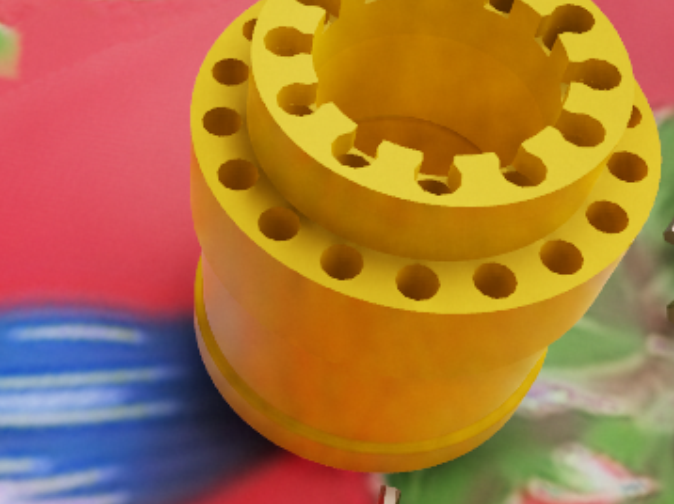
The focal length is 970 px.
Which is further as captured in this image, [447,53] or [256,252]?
[447,53]

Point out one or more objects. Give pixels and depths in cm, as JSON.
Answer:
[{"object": "yellow tiered screwdriver bit holder", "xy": [418, 96], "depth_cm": 12.4}]

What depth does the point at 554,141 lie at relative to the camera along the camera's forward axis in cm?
9.7

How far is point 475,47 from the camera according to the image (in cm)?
11.6

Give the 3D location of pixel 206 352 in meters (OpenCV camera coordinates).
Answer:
(-0.018, 0.014, 0.129)

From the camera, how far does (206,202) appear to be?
0.10 metres

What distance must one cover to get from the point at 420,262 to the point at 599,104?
0.02 metres

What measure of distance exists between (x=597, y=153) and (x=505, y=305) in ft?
0.05

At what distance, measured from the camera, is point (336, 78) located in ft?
0.38

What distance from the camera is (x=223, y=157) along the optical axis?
0.10m

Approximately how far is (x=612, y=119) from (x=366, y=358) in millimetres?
33

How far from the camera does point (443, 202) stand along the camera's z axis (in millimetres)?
91

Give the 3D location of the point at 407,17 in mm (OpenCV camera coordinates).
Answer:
(8, -26, 115)

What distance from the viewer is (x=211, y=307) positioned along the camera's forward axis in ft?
0.40

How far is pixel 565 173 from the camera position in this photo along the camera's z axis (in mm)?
95

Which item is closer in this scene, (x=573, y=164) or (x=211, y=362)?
(x=573, y=164)

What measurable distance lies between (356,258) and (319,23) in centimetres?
2.5
